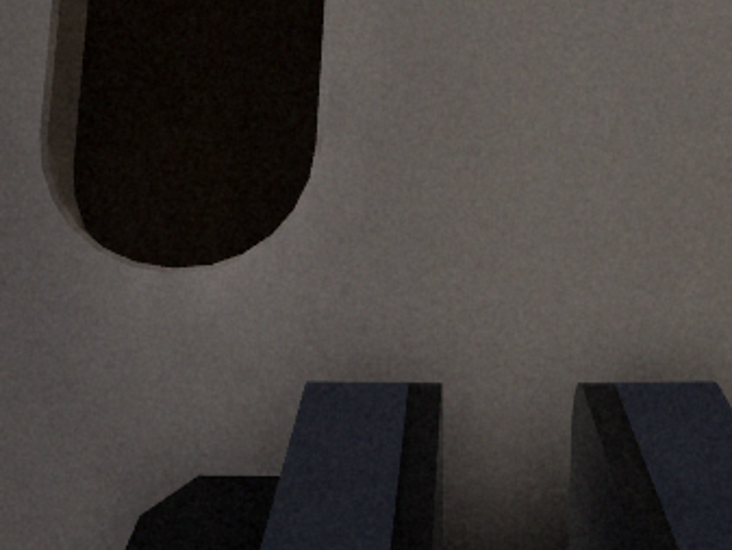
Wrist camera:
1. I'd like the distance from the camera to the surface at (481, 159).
That's 11.8 cm.
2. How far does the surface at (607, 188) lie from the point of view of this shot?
Maybe 11.7 cm.
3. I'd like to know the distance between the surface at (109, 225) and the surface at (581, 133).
Around 11.2 cm, point to point.
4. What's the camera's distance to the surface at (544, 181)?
That's 11.8 cm.
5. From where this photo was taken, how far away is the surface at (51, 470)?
About 11.6 cm.
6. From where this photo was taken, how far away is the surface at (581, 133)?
Around 11.8 cm.
